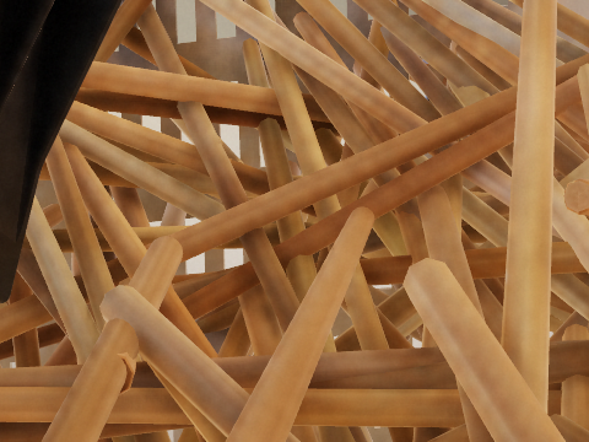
Q: Need the farther of point (269, 219) and point (372, 370) from the camera.
A: Point (269, 219).
Q: Is point (439, 108) or is point (37, 117) the farther one from the camera?
A: Point (439, 108).
Q: Quick one: depth of point (480, 311)?
A: 23.3 cm.
Q: From the camera, how far is point (428, 17)?
A: 39.4 cm.
Q: what depth is point (188, 69) at
A: 44.3 cm.
